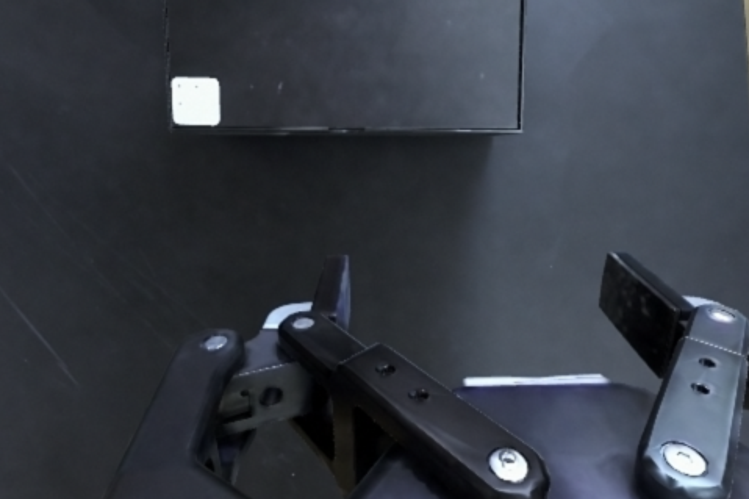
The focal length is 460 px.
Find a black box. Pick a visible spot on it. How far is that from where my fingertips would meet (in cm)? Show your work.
Where the fingertips would meet: at (470, 263), depth ≈ 16.9 cm
Black box: at (357, 64), depth ≈ 25.8 cm
Ahead = object depth − fingertip depth = 25.8 − 16.9 = 8.9 cm
Right of the fingertips ≈ -4.9 cm
Down from the fingertips ≈ -9.6 cm
Total distance = √(ahead² + right² + down²) = √(8.9² + (-4.9)² + (-9.6)²) = 14.0 cm
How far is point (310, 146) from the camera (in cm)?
33.7
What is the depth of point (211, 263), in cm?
34.4
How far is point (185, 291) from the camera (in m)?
0.345
